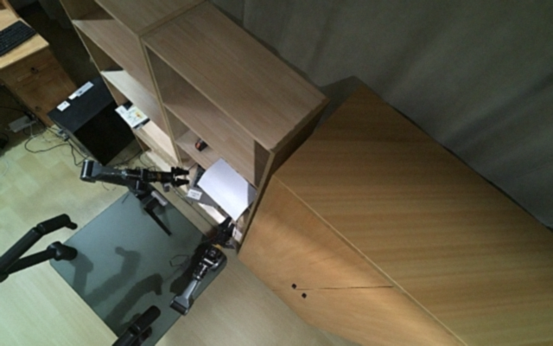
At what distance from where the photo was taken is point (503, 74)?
673 millimetres

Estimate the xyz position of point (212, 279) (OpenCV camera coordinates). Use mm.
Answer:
(-374, 620, 1633)

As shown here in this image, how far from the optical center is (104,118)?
2174mm

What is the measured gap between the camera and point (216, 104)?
0.886 meters

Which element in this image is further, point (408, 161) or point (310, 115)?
point (310, 115)

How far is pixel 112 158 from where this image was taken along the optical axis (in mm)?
2554

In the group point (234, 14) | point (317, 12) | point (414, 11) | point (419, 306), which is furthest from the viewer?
point (234, 14)

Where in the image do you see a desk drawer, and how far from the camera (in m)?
(45,57), 2.138 m

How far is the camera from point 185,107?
1246 millimetres

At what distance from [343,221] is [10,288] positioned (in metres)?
2.639

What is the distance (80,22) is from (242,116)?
41.86 inches

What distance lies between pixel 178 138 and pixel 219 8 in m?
0.697

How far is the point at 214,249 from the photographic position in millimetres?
1421

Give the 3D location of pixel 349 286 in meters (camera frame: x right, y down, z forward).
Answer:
(0.235, 0.365, 0.903)

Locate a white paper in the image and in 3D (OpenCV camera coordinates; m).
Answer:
(240,192), at (-0.190, 0.103, 1.493)

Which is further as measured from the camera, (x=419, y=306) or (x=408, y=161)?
(x=408, y=161)

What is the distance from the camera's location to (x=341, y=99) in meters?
1.125

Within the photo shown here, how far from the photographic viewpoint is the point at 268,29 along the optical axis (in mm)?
1132

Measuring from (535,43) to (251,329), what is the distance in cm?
236.9
